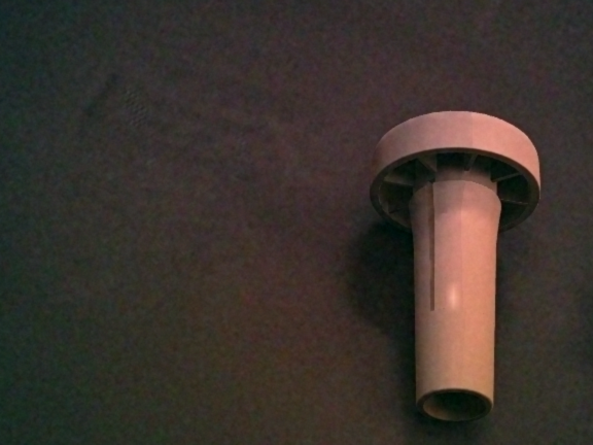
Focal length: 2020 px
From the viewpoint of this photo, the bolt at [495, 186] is 39.1 cm away.
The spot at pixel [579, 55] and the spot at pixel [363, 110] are 5.9 cm apart.
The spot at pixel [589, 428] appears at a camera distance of 38.1 cm.
